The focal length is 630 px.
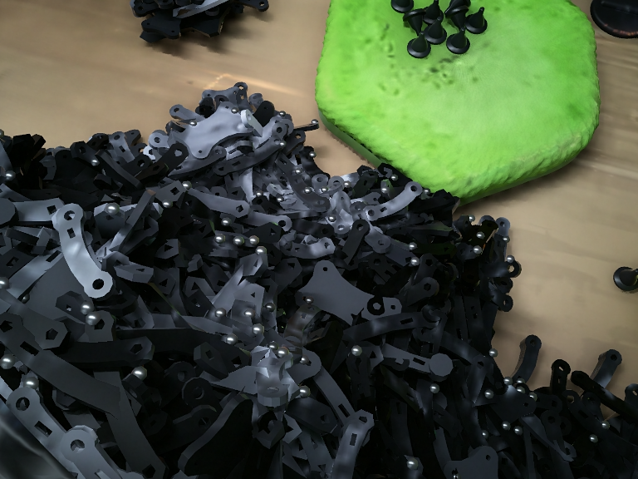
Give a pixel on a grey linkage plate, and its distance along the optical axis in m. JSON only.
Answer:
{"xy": [200, 128], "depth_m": 0.363}

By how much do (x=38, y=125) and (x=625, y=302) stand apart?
1.273ft

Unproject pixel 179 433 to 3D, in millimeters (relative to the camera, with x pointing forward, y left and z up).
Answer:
(194, 43, -59)

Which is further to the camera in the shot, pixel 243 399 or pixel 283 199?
pixel 283 199

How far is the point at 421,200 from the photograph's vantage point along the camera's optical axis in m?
0.364

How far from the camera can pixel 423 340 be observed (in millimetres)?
301

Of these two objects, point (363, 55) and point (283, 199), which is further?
point (363, 55)

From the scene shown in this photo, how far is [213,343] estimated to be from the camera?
0.722 ft

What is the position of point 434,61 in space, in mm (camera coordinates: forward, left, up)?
(413, -75, 116)

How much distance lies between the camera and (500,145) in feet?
1.279

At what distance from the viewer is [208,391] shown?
0.677ft

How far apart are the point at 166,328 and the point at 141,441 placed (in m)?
0.045

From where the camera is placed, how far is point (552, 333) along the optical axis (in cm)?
37.6

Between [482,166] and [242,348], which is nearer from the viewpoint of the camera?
[242,348]

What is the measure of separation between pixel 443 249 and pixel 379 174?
9.3cm

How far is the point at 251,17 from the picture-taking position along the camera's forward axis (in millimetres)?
458

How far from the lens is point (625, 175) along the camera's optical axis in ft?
1.385

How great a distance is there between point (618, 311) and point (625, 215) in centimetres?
6.7
